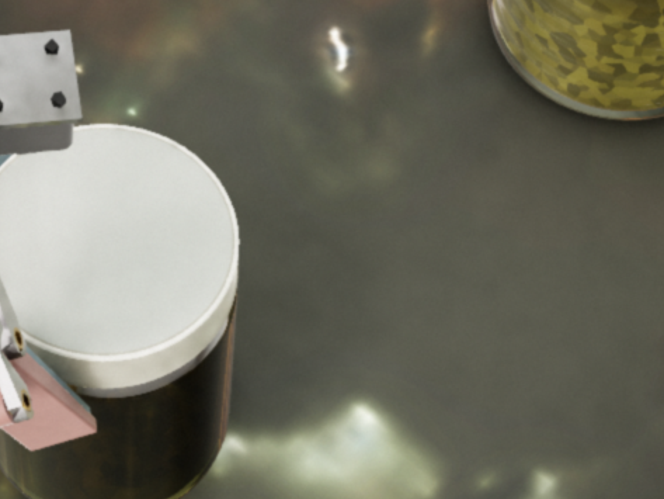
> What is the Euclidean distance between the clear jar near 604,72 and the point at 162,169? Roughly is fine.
approx 20 cm
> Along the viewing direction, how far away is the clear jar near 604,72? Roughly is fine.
Close to 106 cm.
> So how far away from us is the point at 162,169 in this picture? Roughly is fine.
About 92 cm from the camera.
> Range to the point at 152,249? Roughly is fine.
Its depth is about 90 cm.
